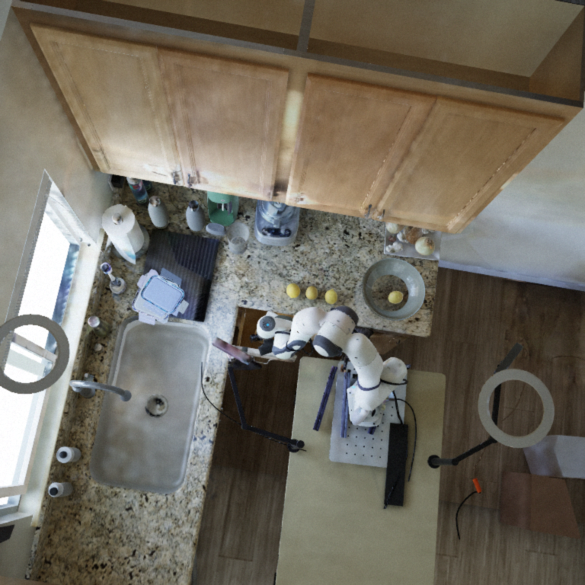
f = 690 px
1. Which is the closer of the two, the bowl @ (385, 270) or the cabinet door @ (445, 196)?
The cabinet door.
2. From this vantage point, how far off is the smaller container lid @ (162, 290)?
3.13 m.
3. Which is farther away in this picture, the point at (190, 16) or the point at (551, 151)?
The point at (551, 151).
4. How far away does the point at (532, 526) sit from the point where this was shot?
3.51 m.
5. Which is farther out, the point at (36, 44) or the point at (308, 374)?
The point at (308, 374).
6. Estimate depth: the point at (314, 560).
2.99 m.
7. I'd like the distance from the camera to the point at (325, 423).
3.13 m.
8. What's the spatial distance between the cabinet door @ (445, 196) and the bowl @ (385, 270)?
0.80 m.
